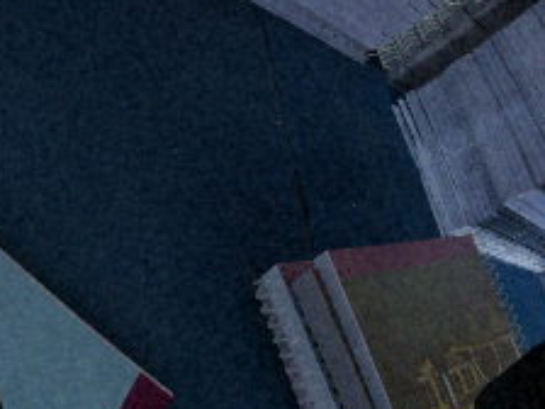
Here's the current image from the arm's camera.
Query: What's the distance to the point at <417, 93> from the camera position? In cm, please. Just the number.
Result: 69.0
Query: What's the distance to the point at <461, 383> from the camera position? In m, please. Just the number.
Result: 0.353
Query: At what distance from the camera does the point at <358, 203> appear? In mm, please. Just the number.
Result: 522
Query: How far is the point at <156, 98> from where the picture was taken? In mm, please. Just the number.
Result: 407
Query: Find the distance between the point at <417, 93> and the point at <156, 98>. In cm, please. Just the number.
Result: 40.0
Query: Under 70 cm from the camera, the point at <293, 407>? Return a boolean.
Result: true
